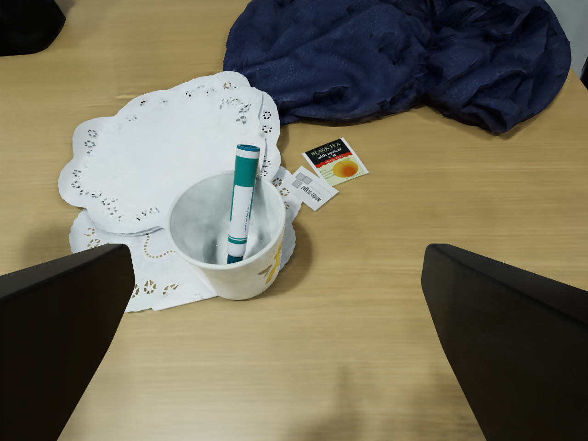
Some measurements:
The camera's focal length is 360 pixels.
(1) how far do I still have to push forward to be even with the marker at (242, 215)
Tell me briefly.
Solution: 212 millimeters forward.
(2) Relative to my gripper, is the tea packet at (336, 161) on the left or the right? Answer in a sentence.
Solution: I'm going with right.
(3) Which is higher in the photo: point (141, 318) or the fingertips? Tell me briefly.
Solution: The fingertips are higher in the photo.
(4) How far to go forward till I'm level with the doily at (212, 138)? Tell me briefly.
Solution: Approximately 386 millimeters.
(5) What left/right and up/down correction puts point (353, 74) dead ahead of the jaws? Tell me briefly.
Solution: 82 millimeters right and 50 millimeters up.
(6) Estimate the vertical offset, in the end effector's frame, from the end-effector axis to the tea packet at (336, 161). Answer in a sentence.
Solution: For the arm to point straight at the tea packet at (336, 161), its up/down shift in the gripper's own frame is 48 millimeters down.
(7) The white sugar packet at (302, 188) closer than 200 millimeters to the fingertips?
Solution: no
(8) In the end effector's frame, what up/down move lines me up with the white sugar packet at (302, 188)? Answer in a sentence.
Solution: Move the gripper 72 millimeters down.
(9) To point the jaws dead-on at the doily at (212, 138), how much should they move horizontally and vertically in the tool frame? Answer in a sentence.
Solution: Move the gripper 100 millimeters left and 26 millimeters down.
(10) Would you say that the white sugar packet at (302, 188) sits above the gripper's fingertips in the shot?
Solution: Yes.
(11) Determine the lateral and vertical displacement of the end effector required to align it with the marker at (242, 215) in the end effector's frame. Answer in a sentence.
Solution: Go 40 millimeters left and 65 millimeters down.
